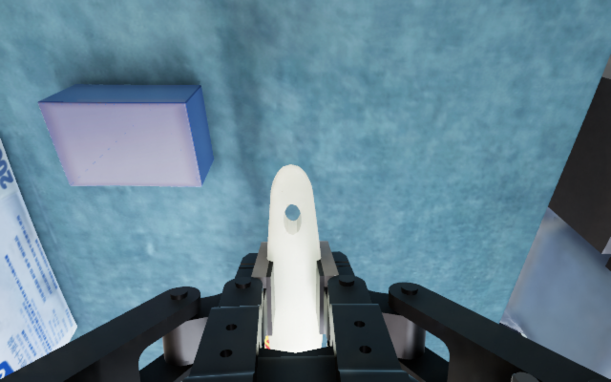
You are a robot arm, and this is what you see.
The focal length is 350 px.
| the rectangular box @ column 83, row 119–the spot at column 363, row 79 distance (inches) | 7 |
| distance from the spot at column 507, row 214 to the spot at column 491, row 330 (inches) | 9 |
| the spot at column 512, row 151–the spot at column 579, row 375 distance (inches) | 9 |
